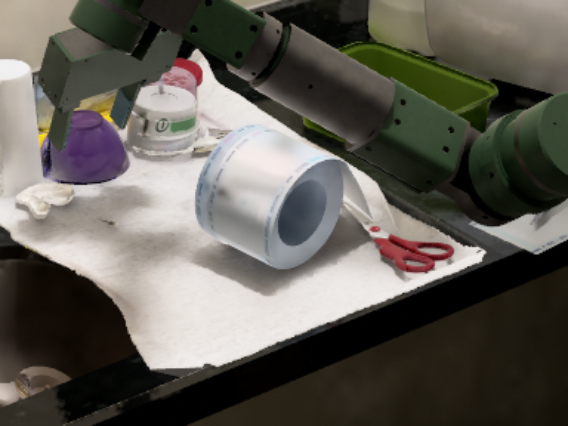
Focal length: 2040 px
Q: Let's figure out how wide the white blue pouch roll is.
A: 0.16 meters
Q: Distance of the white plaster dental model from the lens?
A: 2.32 meters
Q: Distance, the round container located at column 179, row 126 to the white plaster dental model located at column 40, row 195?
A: 0.20 meters
